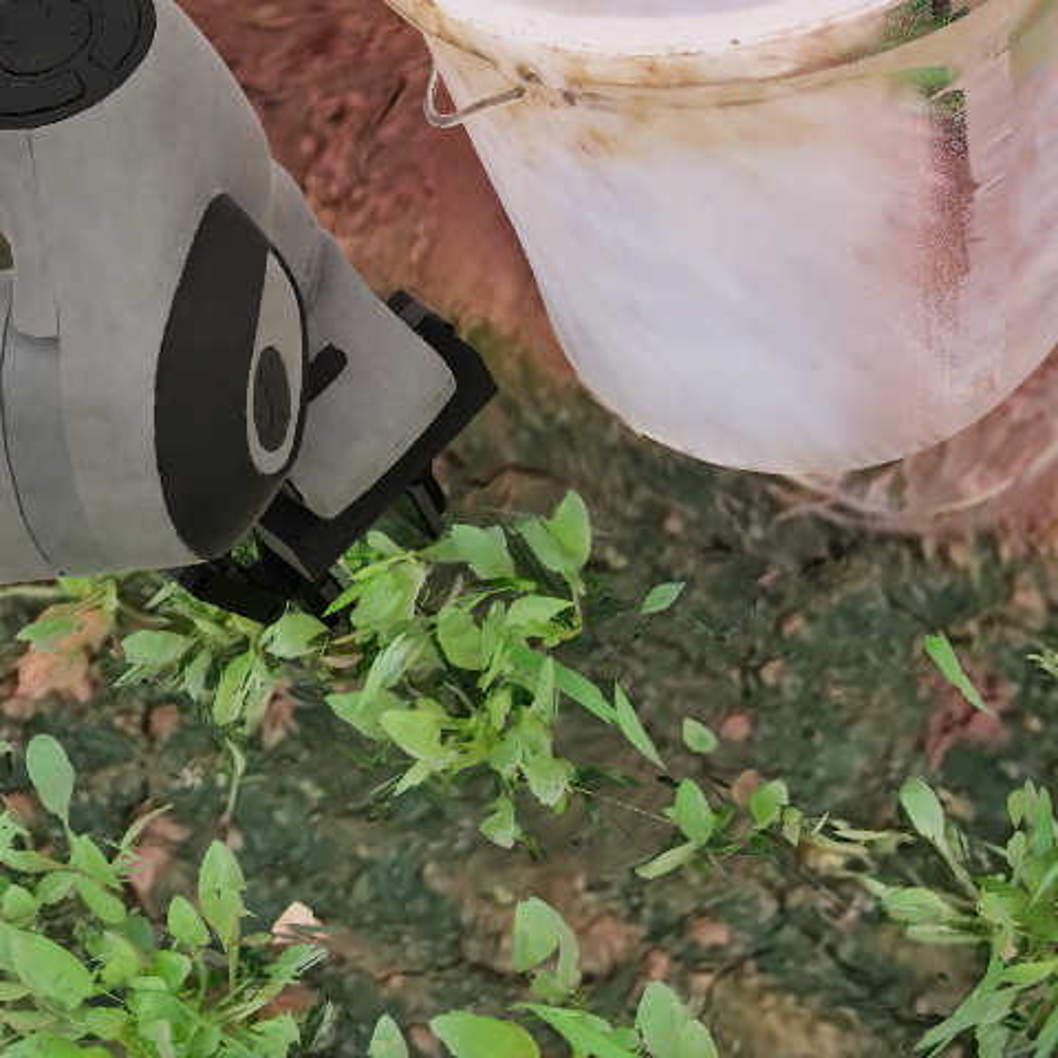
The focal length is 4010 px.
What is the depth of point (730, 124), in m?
1.210
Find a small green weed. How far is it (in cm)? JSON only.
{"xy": [42, 759], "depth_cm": 146.2}
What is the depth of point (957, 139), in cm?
122.9
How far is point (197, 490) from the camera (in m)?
1.184
